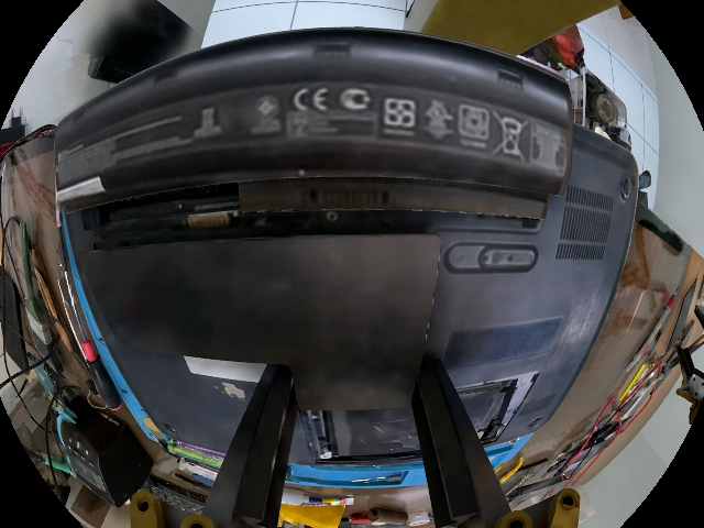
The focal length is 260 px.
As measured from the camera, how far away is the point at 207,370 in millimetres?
108

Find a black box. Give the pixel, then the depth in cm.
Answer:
(118,433), 17.4 cm

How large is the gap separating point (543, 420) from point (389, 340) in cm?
18.1

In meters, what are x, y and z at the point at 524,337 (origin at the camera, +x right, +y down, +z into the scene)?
(0.085, 0.036, 0.105)

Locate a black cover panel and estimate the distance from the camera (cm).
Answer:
(342, 348), 9.0 cm

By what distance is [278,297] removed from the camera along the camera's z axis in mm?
81

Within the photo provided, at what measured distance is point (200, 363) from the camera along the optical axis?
107 mm

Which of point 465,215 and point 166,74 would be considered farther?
point 465,215

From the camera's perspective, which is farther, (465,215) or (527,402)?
(527,402)

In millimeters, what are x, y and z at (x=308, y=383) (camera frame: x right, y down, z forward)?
(-18, 49, 97)

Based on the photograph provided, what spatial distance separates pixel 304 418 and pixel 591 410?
0.39m

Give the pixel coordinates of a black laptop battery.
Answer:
(377, 147)

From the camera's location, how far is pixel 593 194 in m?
0.08

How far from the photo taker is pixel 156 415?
0.425 feet

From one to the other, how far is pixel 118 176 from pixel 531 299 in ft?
0.56

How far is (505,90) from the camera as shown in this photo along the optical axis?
52 mm

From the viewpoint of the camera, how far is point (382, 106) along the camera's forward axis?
0.181 feet

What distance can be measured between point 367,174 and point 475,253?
5.2 centimetres

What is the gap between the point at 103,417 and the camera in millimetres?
181

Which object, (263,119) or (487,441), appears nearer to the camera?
(263,119)
